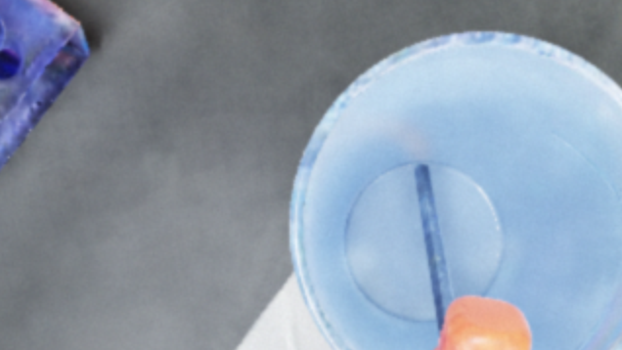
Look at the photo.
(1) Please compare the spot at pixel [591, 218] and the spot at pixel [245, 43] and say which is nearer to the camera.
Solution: the spot at pixel [591, 218]
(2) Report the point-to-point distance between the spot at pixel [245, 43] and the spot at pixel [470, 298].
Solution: approx. 19.2 cm
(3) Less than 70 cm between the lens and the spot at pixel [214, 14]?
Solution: yes
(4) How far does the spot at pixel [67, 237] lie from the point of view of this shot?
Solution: approx. 41.6 cm
